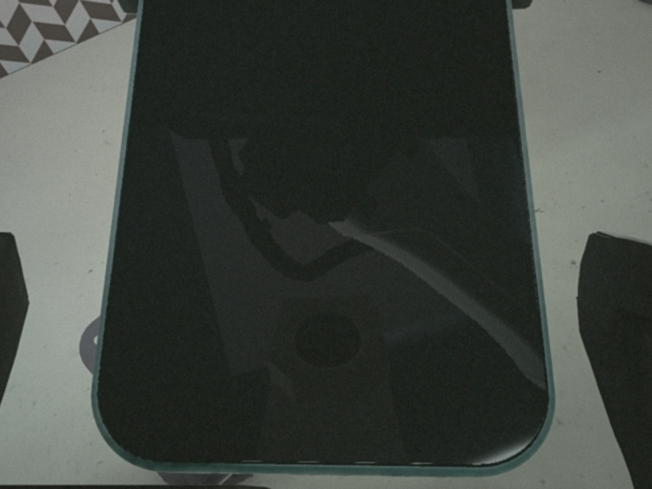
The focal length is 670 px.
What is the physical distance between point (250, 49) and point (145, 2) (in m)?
0.023

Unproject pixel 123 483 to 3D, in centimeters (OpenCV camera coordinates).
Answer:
(-9.6, 11.4, 31.4)

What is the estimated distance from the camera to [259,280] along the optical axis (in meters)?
0.107

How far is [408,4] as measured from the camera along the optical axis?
12.6 centimetres

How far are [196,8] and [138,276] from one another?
0.176ft

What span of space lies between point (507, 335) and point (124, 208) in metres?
0.066

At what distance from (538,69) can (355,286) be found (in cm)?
35.2

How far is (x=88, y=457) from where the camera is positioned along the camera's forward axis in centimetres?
32.9

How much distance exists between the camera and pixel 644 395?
0.096 m

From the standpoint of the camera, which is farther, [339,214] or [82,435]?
[82,435]

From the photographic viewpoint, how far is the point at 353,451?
0.098m

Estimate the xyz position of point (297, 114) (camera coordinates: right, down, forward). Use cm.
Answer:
(-0.5, -2.3, 11.8)

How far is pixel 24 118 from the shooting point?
0.559 meters

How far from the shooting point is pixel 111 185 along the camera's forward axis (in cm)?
46.4

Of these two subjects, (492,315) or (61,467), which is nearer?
(492,315)

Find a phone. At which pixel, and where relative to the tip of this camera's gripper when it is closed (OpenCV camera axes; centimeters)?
(320, 199), offset (0.3, -1.2, 0.1)

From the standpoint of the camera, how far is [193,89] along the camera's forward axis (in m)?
0.120

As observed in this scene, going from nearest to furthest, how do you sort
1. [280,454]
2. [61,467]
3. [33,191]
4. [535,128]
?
[280,454] → [61,467] → [535,128] → [33,191]
